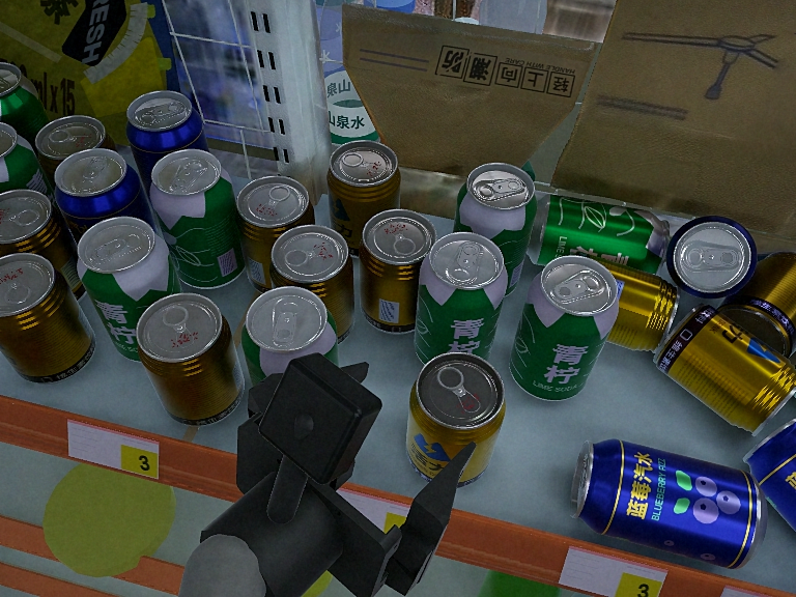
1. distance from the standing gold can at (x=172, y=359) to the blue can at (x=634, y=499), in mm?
319 mm
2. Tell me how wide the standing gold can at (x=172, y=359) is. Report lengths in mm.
63 mm
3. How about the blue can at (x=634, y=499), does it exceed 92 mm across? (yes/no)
no
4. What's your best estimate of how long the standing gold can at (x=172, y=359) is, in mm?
106 mm
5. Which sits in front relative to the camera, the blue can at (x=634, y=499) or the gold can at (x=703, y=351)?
the blue can
